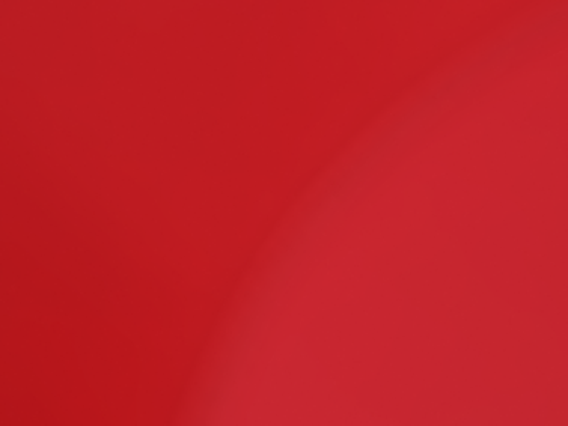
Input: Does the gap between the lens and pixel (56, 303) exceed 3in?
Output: Yes
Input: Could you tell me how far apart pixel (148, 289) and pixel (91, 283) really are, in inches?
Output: Around 0.6in
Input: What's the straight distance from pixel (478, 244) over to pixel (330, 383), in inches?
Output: Around 1.9in
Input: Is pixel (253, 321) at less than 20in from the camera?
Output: Yes
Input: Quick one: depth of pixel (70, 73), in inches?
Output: Around 6.8in
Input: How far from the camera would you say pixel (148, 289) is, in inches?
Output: Around 7.0in
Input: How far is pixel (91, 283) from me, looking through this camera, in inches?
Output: Around 6.6in
